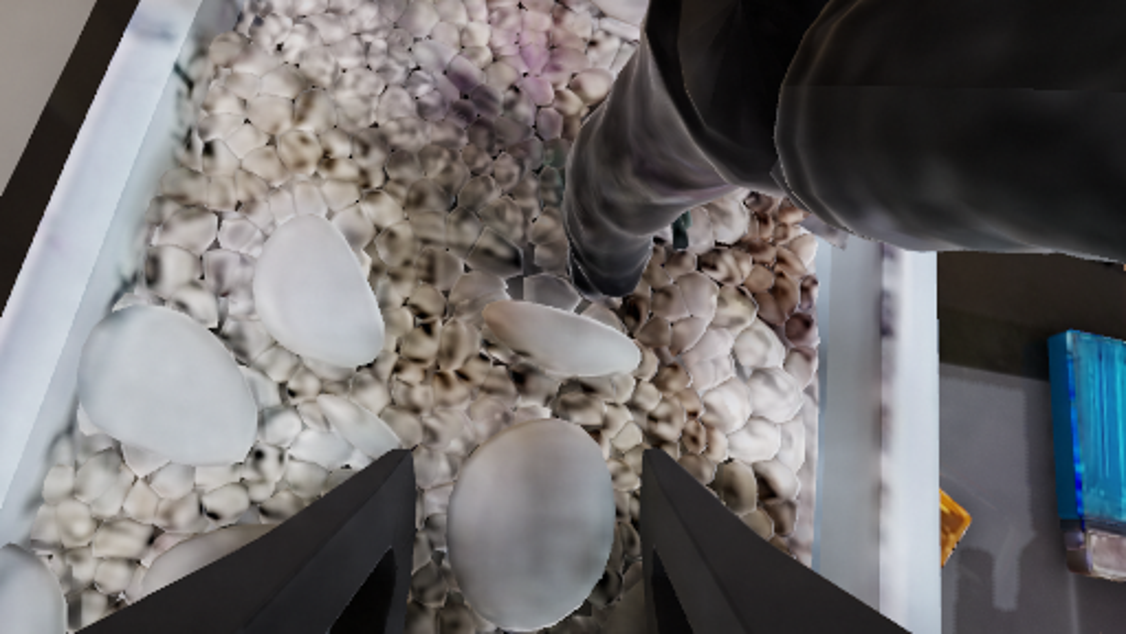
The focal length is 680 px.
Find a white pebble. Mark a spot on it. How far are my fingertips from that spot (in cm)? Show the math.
Where the fingertips would meet: pixel (528, 482), depth ≈ 10.4 cm
White pebble: pixel (548, 472), depth ≈ 10.0 cm
Forward = object depth - fingertip depth = 10.0 - 10.4 = -0.4 cm
Right of the fingertips ≈ 0.3 cm
Down from the fingertips ≈ -0.3 cm
Straight-line distance = √(forward² + right² + down²) = √((-0.4)² + 0.3² + (-0.3)²) = 0.6 cm
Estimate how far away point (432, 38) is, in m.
0.13
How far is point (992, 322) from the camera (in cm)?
25.7
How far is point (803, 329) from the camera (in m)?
0.12
